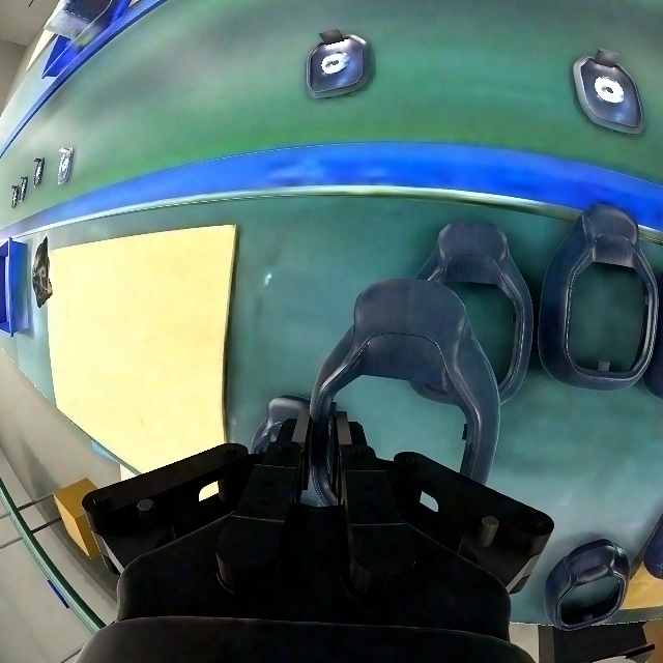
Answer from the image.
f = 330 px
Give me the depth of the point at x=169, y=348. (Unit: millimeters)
325 mm

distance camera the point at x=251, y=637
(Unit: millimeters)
20 mm

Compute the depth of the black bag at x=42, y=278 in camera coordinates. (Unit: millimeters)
444 mm

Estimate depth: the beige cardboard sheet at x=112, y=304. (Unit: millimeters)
365 mm

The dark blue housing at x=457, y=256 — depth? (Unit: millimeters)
187 mm

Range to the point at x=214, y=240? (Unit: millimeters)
283 mm

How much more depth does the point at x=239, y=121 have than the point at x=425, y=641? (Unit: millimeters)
255 mm

